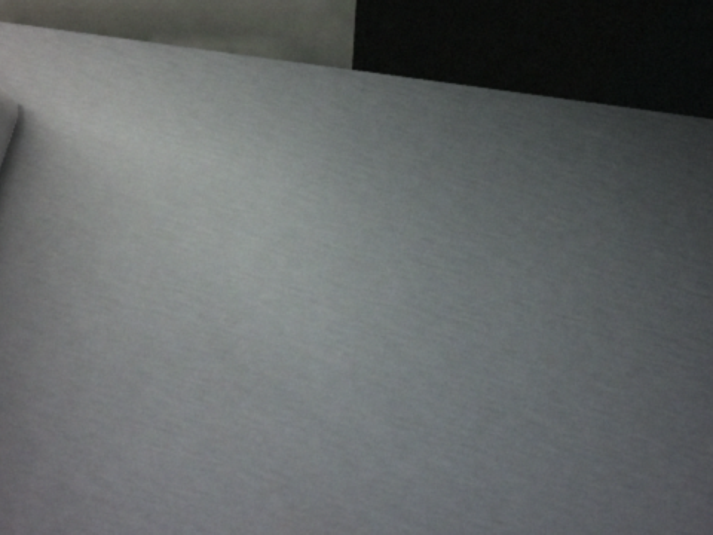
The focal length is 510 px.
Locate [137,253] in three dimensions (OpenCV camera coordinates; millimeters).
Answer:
(-80, -5, 187)

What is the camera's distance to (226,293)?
184 millimetres

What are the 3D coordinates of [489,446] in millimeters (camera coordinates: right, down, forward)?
(45, 61, 174)

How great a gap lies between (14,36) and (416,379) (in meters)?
0.213

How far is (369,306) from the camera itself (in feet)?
0.608

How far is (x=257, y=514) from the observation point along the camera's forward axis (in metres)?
0.165

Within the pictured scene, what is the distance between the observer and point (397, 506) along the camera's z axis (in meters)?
0.167

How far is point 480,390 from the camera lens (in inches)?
7.05

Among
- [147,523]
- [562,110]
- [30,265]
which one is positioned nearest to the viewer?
[147,523]

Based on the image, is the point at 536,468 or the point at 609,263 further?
the point at 609,263

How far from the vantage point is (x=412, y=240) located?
0.634 feet

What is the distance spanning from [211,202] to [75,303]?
0.197ft

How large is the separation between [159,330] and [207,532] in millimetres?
68

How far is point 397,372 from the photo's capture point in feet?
0.589

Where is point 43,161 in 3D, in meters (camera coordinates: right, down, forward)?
(-0.120, -0.041, 0.195)

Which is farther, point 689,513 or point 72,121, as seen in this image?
point 72,121

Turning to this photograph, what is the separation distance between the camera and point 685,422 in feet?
0.589

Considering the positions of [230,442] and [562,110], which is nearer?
[230,442]

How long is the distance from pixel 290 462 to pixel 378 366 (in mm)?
43

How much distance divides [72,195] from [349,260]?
0.353 feet

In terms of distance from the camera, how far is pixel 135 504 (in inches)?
6.44

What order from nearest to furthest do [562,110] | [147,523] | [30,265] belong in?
[147,523] < [30,265] < [562,110]

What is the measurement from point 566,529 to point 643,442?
4.0cm
